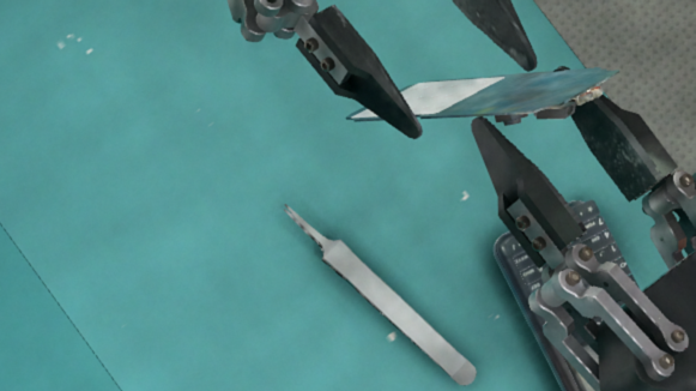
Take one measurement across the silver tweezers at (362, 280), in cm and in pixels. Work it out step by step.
Real size ≈ 12.7 cm
Opposite edges: (289, 211), (471, 382)
Apparent size = √((471 − 289)² + (382 − 211)²) = 250 px
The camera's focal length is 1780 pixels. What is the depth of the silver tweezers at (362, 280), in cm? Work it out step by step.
Distance = focal length × real size ÷ apparent size = 1780 × 12.7 ÷ 250 = 90.4 cm
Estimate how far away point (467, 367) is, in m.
0.909
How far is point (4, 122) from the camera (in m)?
0.932
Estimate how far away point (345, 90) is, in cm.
69.2
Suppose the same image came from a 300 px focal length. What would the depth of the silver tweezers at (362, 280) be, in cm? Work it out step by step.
Distance = focal length × real size ÷ apparent size = 300 × 12.7 ÷ 250 = 15.2 cm
